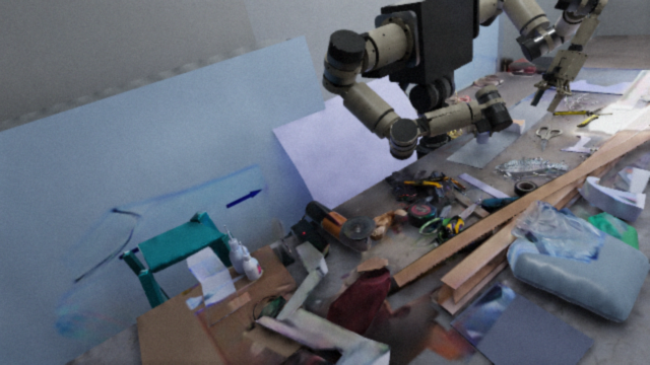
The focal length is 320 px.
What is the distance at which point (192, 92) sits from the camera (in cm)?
158.0

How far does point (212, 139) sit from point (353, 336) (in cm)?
131.1

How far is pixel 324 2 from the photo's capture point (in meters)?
2.295

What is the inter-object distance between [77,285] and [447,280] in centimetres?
166.2

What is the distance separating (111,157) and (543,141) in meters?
1.782

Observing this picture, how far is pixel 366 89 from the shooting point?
0.995m

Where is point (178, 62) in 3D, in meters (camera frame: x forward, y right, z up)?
(1.936, -0.876, 0.718)

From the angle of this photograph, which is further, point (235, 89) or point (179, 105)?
point (235, 89)

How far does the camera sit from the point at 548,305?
0.657m

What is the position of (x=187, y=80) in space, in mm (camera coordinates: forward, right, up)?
(1557, -661, 490)

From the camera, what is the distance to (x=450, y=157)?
121.6cm

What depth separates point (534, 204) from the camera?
797mm

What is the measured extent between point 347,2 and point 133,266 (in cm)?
219.6

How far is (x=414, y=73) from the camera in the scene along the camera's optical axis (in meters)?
1.162

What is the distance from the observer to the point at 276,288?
0.831 meters

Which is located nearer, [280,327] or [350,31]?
[280,327]

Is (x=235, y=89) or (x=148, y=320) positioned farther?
(x=235, y=89)
